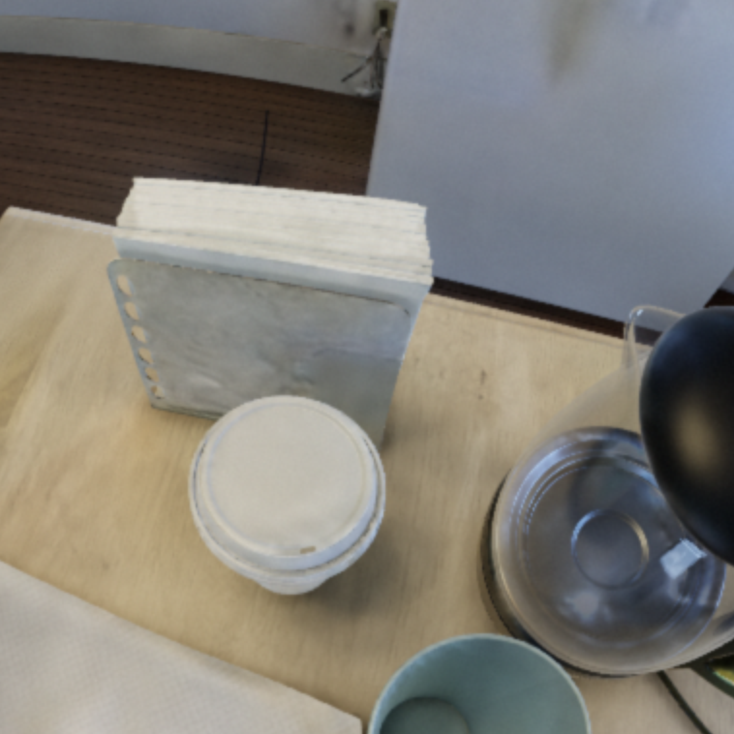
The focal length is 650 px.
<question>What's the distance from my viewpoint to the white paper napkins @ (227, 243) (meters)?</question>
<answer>0.278 meters</answer>
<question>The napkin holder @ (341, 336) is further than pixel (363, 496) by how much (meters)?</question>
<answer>0.044 meters</answer>
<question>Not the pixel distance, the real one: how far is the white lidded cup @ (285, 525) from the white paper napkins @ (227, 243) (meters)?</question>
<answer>0.124 meters</answer>
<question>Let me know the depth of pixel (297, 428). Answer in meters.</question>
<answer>0.292 meters</answer>
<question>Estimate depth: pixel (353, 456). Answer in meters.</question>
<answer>0.288 meters</answer>
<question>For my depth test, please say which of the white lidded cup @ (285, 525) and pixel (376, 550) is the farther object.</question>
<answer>pixel (376, 550)</answer>
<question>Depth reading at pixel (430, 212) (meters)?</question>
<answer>1.402 meters</answer>
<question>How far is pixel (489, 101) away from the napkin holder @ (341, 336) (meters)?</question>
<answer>0.975 meters</answer>
